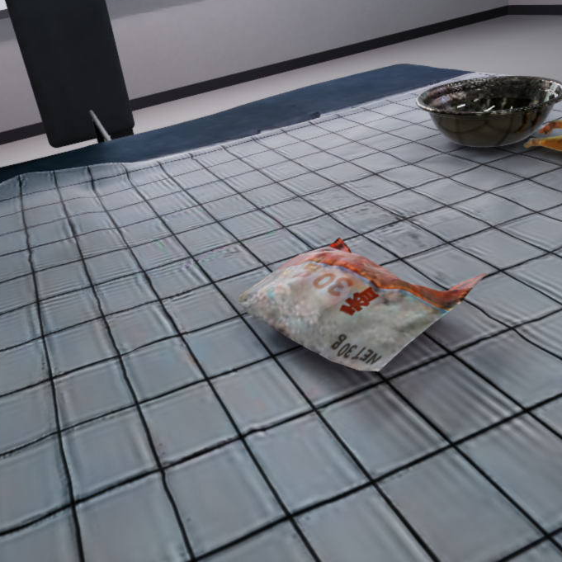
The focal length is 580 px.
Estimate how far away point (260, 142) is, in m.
0.671
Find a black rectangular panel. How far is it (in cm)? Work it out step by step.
Location: (82, 44)
Edges: (21, 52), (113, 31)
Size in the image = √((113 - 21)² + (52 - 31)²) = 94 px
Actual size ≈ 21.8 cm
Distance from the camera = focal length · actual size / size in the image = 580 · 21.8 / 94 = 134.5 cm
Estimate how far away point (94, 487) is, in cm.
24.7
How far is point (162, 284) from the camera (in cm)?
40.5
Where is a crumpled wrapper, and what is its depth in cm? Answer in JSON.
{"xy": [354, 302], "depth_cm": 29.4}
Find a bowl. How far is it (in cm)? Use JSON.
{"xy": [472, 113], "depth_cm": 49.8}
